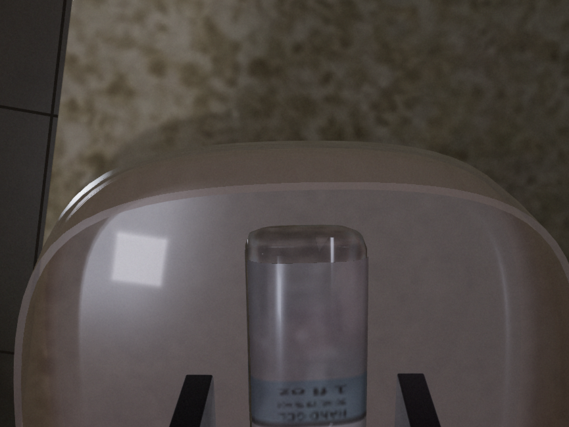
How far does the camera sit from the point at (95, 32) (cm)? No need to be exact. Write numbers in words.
twenty-two centimetres
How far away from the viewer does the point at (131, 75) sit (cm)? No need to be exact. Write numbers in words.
twenty-two centimetres
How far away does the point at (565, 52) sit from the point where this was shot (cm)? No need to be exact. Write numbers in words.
twenty-three centimetres
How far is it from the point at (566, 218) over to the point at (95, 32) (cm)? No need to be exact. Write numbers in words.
fifteen centimetres
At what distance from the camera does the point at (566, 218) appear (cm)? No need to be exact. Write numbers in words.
twenty-four centimetres
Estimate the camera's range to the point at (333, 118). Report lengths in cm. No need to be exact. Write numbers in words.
twenty-three centimetres
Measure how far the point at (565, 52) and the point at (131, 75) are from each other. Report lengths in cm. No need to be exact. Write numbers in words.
thirteen centimetres
